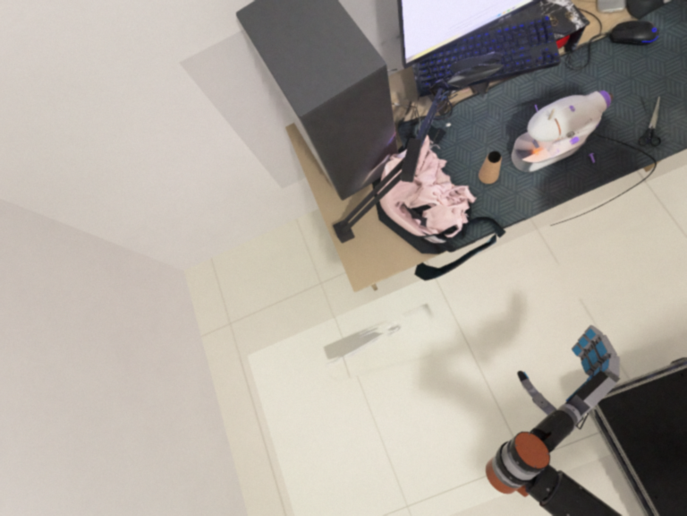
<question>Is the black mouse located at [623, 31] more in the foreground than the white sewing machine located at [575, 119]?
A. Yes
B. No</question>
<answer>B</answer>
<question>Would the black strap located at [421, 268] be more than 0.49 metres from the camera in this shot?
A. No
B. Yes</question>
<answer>B</answer>
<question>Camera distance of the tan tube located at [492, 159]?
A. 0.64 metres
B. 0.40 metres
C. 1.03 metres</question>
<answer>C</answer>
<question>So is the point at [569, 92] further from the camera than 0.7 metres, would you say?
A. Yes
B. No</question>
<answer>A</answer>
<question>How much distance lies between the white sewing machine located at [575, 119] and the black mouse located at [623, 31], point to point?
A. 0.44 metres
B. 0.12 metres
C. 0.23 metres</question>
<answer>A</answer>
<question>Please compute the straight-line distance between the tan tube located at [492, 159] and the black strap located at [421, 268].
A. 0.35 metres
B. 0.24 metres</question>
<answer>A</answer>
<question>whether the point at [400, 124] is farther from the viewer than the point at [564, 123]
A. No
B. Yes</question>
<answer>B</answer>
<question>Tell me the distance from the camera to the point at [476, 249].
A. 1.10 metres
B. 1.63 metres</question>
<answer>A</answer>
